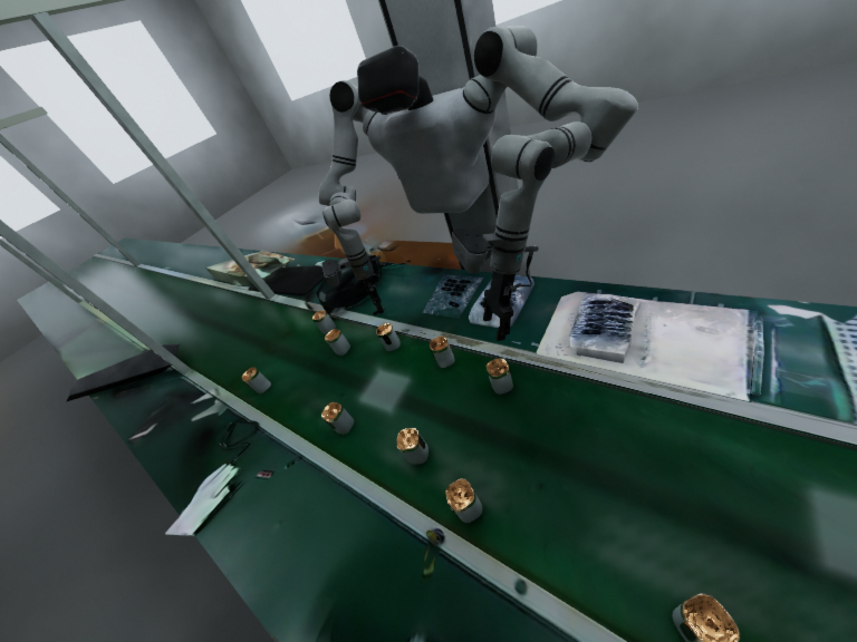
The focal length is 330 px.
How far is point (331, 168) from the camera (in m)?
0.968
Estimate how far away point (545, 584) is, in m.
0.528
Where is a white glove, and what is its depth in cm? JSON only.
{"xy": [188, 524], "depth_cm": 79.7}
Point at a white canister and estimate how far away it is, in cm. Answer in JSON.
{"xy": [464, 497], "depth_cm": 59.0}
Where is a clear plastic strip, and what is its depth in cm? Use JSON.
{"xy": [758, 326], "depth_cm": 69.8}
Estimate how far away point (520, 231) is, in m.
0.546
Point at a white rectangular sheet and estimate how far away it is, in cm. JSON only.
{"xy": [722, 353], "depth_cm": 69.3}
